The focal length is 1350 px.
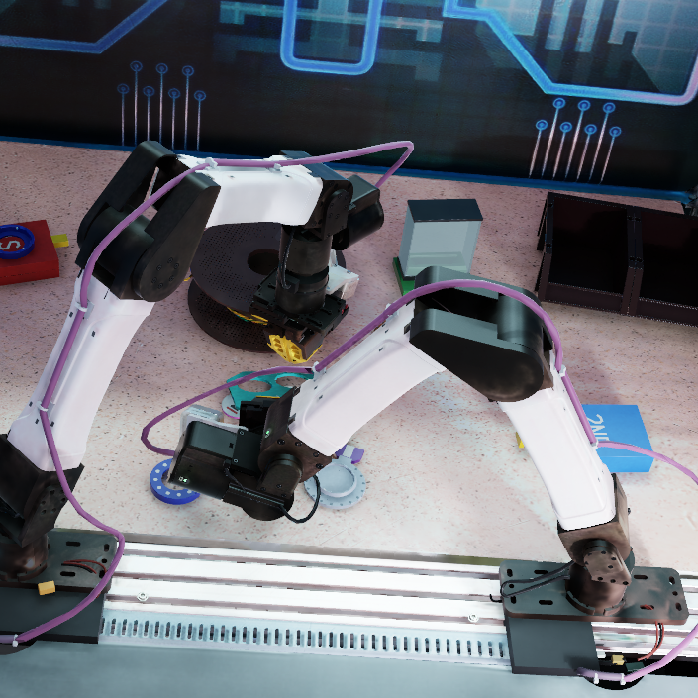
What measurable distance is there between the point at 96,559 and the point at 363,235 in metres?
0.462

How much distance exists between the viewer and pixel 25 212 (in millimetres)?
1853

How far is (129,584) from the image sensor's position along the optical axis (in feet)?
4.680

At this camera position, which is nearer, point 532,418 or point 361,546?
point 532,418

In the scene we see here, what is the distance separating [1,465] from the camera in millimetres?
1324

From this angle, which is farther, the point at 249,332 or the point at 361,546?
the point at 249,332

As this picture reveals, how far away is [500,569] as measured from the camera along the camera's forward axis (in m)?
1.468

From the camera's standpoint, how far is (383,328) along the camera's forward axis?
124.9cm

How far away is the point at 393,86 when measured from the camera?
76.78 inches

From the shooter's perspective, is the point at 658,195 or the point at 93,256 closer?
the point at 93,256

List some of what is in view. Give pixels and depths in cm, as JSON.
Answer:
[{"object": "cover", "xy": [437, 227], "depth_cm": 176.3}]

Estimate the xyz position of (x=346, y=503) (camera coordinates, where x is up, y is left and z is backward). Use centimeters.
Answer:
(-17.5, 0.3, -153.3)

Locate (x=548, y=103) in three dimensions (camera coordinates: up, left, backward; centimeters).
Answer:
(35.7, -29.1, -197.3)

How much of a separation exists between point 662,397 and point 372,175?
1.830 ft

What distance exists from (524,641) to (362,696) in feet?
0.600

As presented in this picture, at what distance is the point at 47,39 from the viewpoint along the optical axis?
188.9 centimetres

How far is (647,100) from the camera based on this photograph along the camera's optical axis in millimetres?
1970

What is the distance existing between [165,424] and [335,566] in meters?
0.275
